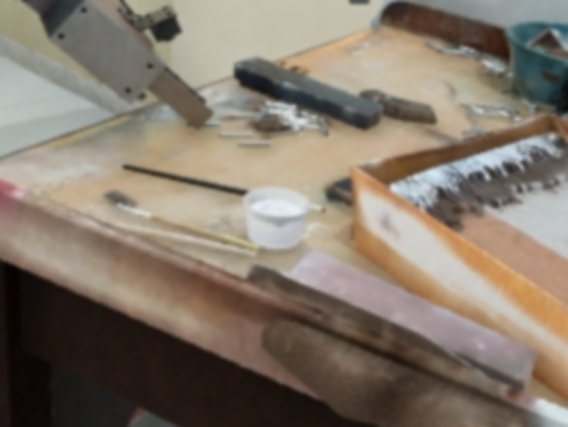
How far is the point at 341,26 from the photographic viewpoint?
8.097 feet

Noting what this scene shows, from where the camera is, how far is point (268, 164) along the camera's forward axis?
90.1cm

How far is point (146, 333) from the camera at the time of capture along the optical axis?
0.733m

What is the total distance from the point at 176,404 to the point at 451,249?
0.761 ft

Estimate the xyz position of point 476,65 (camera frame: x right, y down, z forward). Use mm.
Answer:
(239, -183, 1241)

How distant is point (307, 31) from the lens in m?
2.550

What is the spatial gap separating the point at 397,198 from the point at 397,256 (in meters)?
0.043

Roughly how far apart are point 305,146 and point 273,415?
0.327 meters

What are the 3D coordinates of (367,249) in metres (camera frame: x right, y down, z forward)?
(0.063, 0.027, 0.756)

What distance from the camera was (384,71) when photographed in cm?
117.6

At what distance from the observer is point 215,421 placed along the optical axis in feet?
2.374

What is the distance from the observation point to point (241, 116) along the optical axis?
3.244 feet

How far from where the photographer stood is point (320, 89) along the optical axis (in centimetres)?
103.8

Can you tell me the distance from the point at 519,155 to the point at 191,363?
0.350 m
